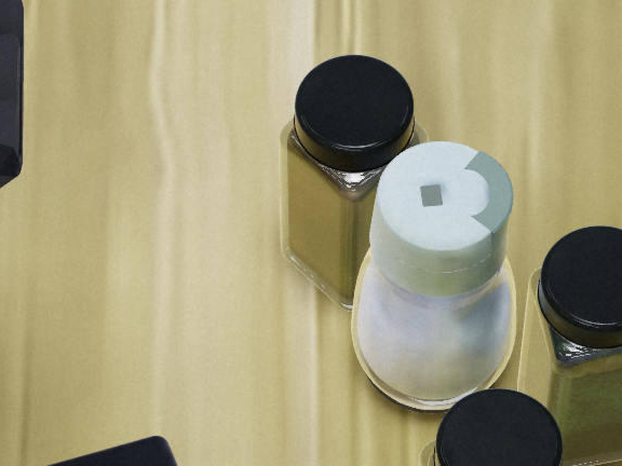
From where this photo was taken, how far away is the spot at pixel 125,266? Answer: 1.24 m
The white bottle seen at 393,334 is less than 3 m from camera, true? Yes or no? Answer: yes
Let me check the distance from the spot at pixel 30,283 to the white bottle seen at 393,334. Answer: 0.16 m
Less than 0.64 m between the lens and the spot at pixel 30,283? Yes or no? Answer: no
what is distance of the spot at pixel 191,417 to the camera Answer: 1.20 m
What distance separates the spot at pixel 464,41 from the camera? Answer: 1.29 m
